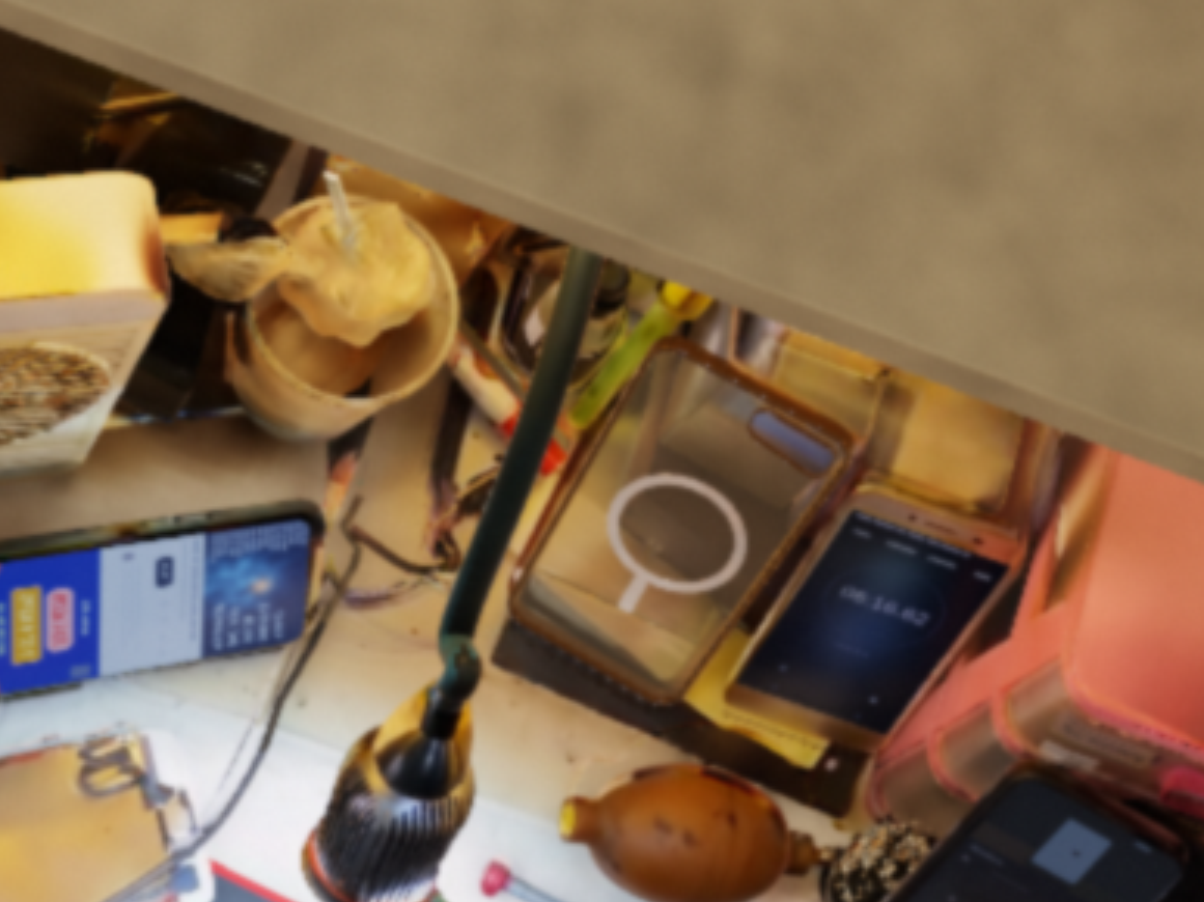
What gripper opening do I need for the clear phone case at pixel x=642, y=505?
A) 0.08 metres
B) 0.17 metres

A

